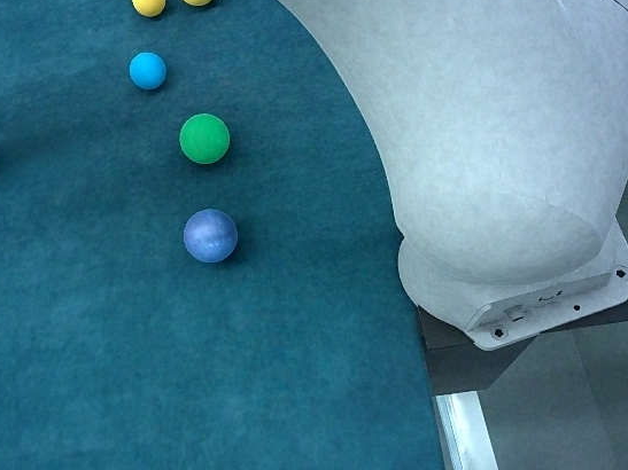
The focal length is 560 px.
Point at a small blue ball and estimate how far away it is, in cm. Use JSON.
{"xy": [153, 67], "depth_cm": 76.8}
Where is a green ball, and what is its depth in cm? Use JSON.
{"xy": [196, 143], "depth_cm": 68.3}
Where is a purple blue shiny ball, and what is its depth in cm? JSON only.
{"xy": [201, 240], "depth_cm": 62.3}
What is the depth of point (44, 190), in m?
0.778
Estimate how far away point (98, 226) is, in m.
0.733
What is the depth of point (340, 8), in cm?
23.1
